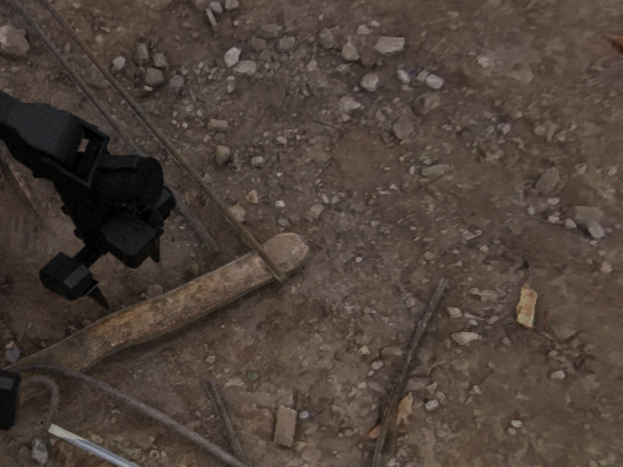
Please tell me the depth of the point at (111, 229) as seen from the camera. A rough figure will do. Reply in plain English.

The point at (111, 229) has a depth from the camera of 3.0 metres.

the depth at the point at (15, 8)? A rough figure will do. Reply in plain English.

Judging by eye, the point at (15, 8) is 3.5 metres from the camera.

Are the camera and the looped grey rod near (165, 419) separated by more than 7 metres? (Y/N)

N

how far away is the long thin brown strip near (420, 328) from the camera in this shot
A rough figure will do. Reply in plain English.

The image puts the long thin brown strip near (420, 328) at a depth of 3.2 metres.

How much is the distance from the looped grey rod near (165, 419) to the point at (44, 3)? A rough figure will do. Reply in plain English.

The looped grey rod near (165, 419) and the point at (44, 3) are 0.7 metres apart.

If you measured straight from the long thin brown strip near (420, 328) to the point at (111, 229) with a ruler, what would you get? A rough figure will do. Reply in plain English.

A straight line from the long thin brown strip near (420, 328) to the point at (111, 229) would be 0.5 metres long.

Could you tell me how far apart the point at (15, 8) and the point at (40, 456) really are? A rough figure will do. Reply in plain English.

The segment joining the point at (15, 8) and the point at (40, 456) has a length of 0.7 metres.

